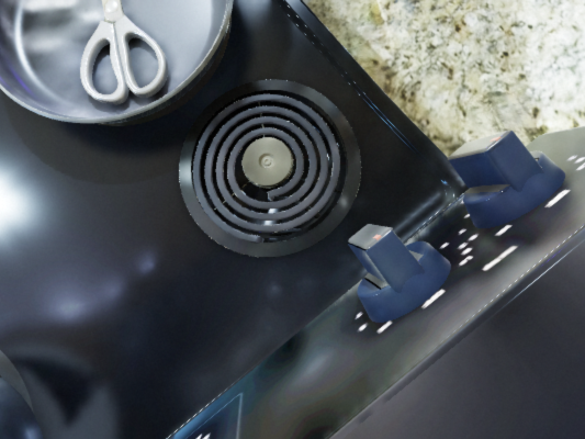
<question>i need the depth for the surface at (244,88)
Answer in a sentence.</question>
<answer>Along the camera's viewing axis, the surface at (244,88) is 49 centimeters out.</answer>
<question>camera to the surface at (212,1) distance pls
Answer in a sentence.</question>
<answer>The estimated depth of the surface at (212,1) from the camera is 50 centimeters.</answer>
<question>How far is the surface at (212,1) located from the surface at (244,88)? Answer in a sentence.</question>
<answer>Going straight from the surface at (212,1) to the surface at (244,88) covers 10 centimeters.</answer>
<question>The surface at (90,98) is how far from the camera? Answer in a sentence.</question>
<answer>The distance from the camera to the surface at (90,98) is 49 centimeters.</answer>
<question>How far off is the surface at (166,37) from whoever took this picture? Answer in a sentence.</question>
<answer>The estimated depth of the surface at (166,37) from the camera is 49 centimeters.</answer>
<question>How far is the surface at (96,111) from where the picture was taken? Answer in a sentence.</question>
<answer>The distance between the camera and the surface at (96,111) comes out to 49 centimeters.</answer>
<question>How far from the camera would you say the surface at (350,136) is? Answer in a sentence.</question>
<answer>The distance between the camera and the surface at (350,136) comes out to 47 centimeters.</answer>
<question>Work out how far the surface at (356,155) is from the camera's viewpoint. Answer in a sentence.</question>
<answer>Seen from the camera, the surface at (356,155) lies at a depth of 47 centimeters.</answer>
